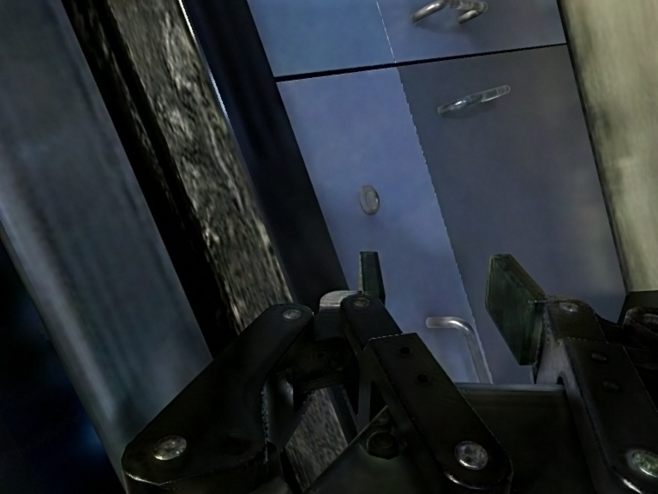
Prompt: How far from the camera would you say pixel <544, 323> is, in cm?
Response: ~11.8 cm

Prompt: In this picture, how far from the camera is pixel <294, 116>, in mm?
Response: ~268 mm

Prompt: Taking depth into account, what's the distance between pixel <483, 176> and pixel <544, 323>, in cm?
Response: ~36.2 cm

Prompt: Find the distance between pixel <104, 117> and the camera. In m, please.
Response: ~0.231 m

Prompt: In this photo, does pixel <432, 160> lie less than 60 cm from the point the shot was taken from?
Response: Yes

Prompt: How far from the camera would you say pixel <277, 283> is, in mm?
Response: ~233 mm

